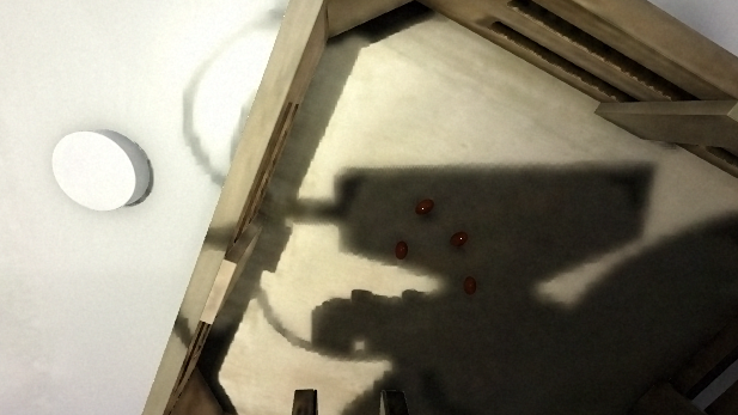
### Along the viewing direction, how far away is the surface at (366, 356)? A rough figure will do.
19 cm.

### Depth check: which is nearer the camera, the white lid at (99, 163) or the surface at (508, 309)?
The white lid at (99, 163).

### 30 cm: is the surface at (614, 391) farther than that from the camera? True or false?
False.

### Camera-wise, the surface at (697, 239) or the surface at (99, 269), which is closer?
The surface at (99, 269).

### The surface at (449, 221) is how far from the camera? A rough figure will do.
16 cm.

### What's the camera's distance to the surface at (389, 177)? A rough figure will do.
15 cm.

